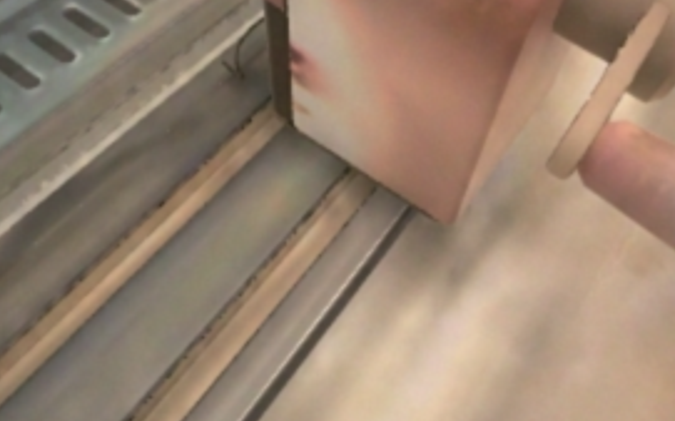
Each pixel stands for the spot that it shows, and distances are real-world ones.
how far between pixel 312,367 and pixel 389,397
1.7 centimetres.
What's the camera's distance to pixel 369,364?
13.7 centimetres.
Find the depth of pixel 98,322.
14.0 centimetres.
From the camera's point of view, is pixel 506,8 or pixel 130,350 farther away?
Pixel 130,350.
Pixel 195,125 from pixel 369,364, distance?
7.5 centimetres.
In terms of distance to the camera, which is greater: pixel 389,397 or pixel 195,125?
Pixel 195,125.
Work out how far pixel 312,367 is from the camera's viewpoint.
13.7 centimetres.
